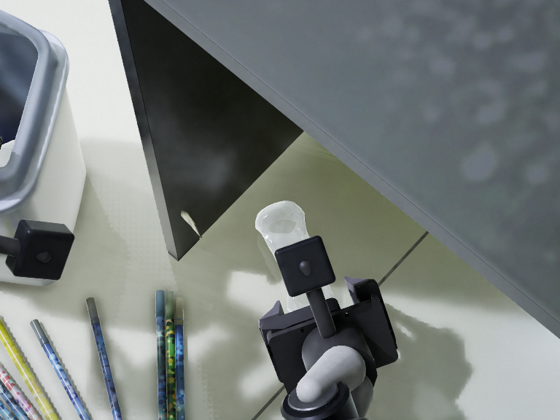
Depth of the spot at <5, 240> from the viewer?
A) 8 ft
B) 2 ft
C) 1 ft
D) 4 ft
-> D)
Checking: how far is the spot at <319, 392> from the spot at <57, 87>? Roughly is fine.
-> 1 ft
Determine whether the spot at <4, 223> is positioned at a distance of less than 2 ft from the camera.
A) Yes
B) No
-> B)
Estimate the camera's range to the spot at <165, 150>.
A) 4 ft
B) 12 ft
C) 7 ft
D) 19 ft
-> A)
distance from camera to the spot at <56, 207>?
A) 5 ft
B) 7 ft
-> A)
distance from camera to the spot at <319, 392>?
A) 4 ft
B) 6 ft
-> A)
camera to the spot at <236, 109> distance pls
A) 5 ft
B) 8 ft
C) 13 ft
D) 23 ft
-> A)
